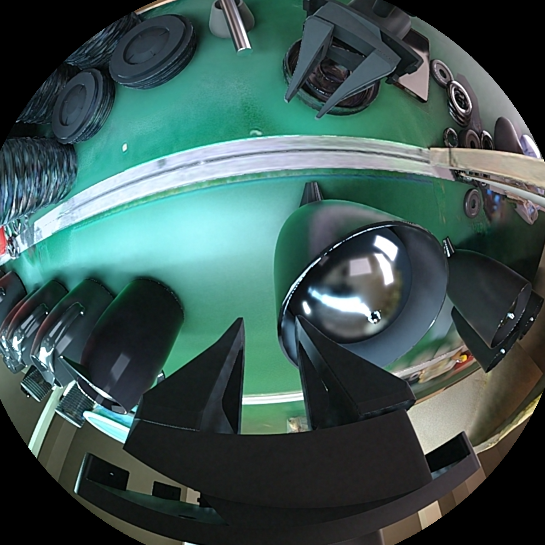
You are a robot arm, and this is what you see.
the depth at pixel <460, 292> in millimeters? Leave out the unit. 242
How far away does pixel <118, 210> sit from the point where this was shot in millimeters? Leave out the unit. 247
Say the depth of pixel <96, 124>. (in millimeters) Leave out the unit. 162
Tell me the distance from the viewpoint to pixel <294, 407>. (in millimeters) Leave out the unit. 518
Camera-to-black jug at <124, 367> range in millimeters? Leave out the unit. 172
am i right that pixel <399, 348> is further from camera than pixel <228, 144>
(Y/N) N
